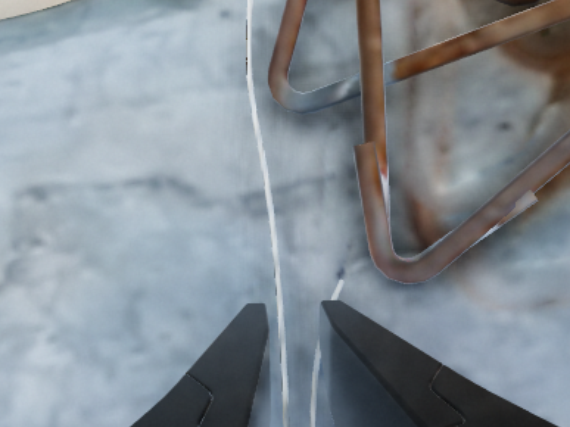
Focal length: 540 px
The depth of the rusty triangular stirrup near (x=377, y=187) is 5.2 inches.
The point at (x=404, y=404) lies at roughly 2.7 inches from the camera.
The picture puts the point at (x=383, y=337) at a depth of 3.5 inches.
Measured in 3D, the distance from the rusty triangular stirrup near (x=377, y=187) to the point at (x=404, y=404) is 2.8 inches.
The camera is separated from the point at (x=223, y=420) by 2.5 inches.
